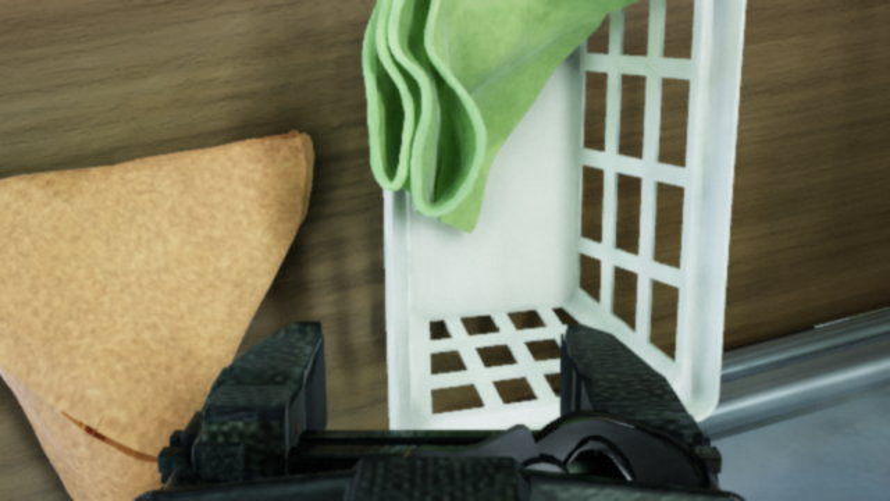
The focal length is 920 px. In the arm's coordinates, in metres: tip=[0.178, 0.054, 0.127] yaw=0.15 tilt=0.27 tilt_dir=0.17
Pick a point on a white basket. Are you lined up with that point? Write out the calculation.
White basket: pixel (531, 233)
Going straight down, the gripper lands at: (402, 321)
Gap right in the picture: about 0.058 m
Gap up in the picture: about 0.009 m
Picture right, in the arm's axes = (cos(yaw), sin(yaw)) = (cos(0.15), sin(0.15)) = (0.989, 0.149)
Picture up, in the arm's axes = (-sin(yaw), cos(yaw)) = (-0.149, 0.989)
Move = gap right * picture right + gap up * picture up = 0.058 * (0.989, 0.149) + 0.009 * (-0.149, 0.989) = (0.056, 0.018) m
Goal = tip + move = (0.178, 0.054) + (0.056, 0.018) = (0.234, 0.072) m
Distance to move = sqrt(0.056^2 + 0.018^2) = 0.059 m
Lined up (within 0.02 m)? 0.059 >= 0.02, so no
